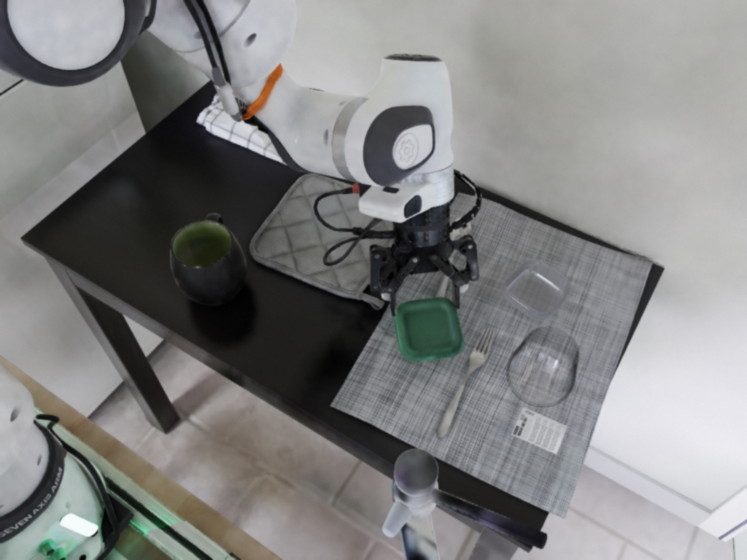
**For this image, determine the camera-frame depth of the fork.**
96.8 cm from the camera.

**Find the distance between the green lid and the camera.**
Estimated at 93.3 cm.

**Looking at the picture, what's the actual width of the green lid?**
I'd put it at 9.0 cm.

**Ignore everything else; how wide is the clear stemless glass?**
9.0 cm, roughly.

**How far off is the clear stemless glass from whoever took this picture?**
Somewhere near 95.1 cm.

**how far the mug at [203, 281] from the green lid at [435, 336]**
roughly 33.1 cm

